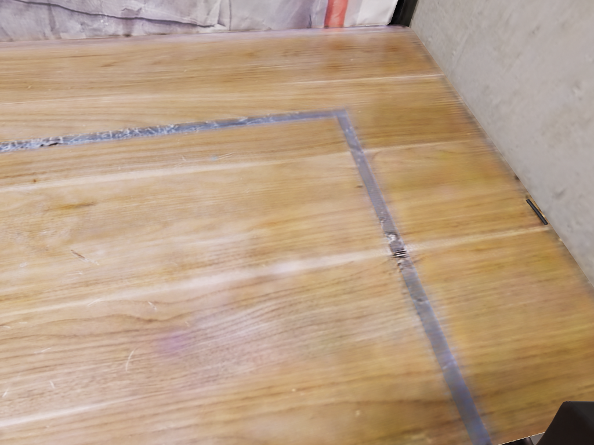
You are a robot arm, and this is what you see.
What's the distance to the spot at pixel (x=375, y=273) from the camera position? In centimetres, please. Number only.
44.7
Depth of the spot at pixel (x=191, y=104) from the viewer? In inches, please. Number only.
23.4
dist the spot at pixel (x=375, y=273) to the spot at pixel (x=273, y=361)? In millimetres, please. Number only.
159
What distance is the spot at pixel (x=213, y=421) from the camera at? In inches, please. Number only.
13.7
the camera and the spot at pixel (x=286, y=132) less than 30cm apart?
nope
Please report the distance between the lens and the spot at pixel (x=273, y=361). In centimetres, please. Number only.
38.2
